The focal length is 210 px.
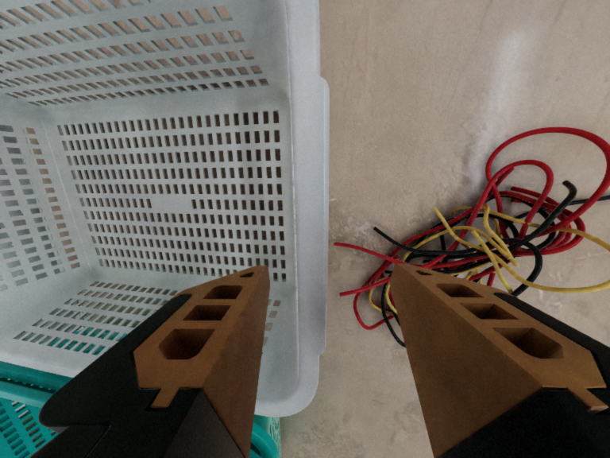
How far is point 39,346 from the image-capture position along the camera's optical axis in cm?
19.6

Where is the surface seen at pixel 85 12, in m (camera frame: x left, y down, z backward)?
(0.120, -0.118, -0.115)

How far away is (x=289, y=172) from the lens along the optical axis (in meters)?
0.20

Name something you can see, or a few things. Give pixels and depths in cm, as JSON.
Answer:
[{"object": "white basket", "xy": [303, 136], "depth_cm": 9.3}]

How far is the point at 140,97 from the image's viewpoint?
0.19 meters

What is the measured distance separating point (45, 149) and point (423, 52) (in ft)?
1.27

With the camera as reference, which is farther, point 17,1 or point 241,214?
point 241,214

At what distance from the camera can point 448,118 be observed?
17.0 centimetres

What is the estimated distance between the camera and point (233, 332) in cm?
5.4

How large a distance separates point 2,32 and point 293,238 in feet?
0.76

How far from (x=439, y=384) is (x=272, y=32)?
17.4cm

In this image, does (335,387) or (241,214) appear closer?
(241,214)

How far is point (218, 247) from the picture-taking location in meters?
0.23

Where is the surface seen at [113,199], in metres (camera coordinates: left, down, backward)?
(0.229, -0.035, -0.253)

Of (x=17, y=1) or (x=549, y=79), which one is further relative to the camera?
(x=549, y=79)

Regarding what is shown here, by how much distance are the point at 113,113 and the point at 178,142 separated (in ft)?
0.25

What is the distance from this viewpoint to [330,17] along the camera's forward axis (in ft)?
0.55

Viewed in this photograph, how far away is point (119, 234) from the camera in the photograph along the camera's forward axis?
0.842 feet
